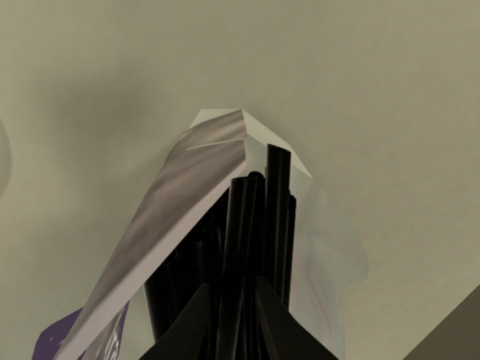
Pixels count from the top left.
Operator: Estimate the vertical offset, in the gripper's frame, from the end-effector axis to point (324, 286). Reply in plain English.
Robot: Shift 2.9 centimetres down.
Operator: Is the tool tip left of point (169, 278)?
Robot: no
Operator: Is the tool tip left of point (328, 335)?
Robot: yes
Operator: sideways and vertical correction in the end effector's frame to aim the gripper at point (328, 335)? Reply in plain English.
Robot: Go 5.7 centimetres right and 6.9 centimetres down.
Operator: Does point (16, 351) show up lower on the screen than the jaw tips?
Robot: Yes.
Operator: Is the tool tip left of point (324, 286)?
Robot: yes
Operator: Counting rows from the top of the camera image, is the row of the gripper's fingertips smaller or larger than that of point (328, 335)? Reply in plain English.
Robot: The row number is smaller for the gripper's fingertips.
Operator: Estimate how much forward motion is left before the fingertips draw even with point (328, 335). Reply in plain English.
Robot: Still 3.4 centimetres.
